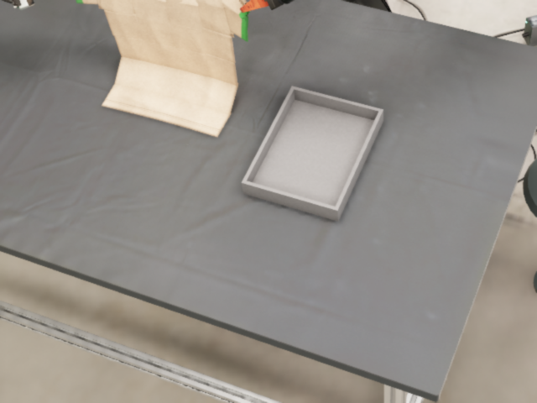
**Question:** How about the box, does it exceed 0.3 m across?
A) Yes
B) No
**Answer:** B

**Question:** Work out how far the box is from the camera's viewpoint.
A) 3.94 m
B) 2.24 m
**Answer:** B

